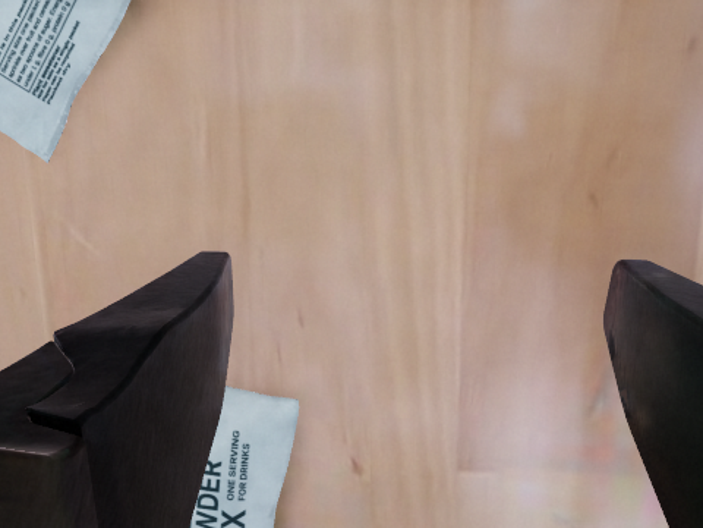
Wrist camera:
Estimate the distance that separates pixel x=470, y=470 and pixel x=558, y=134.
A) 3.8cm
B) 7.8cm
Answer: B
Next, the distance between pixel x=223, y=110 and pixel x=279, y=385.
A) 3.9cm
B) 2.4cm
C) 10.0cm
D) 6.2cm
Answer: D
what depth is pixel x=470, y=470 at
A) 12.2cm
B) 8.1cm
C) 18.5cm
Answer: C
